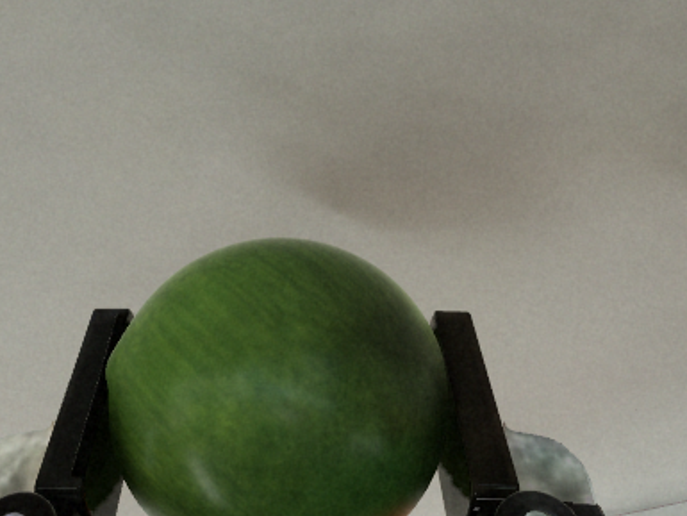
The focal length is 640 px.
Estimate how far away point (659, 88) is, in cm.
13.7
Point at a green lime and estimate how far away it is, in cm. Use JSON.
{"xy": [314, 350], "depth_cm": 9.5}
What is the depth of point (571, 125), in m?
0.14
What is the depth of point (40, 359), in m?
0.24
